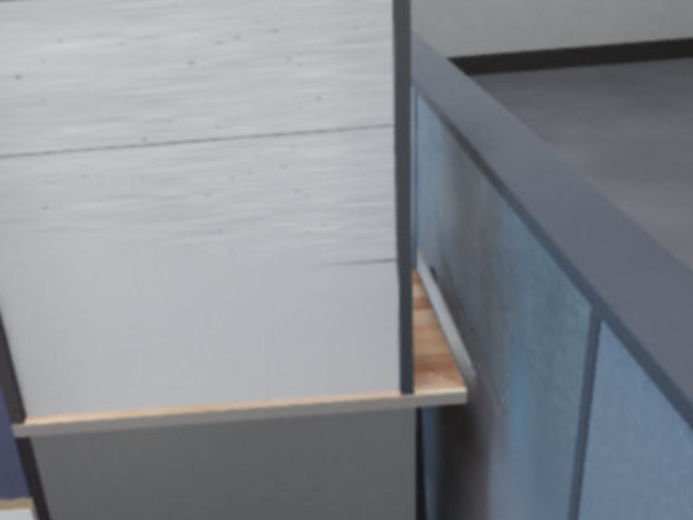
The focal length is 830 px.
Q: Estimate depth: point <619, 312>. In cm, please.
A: 44.1 cm
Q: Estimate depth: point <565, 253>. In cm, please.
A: 51.4 cm
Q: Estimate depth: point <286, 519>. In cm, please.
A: 73.8 cm
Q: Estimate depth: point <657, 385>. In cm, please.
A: 39.7 cm
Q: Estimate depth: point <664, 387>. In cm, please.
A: 39.0 cm
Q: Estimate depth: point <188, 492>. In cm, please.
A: 71.6 cm
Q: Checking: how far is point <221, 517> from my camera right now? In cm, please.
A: 73.1 cm
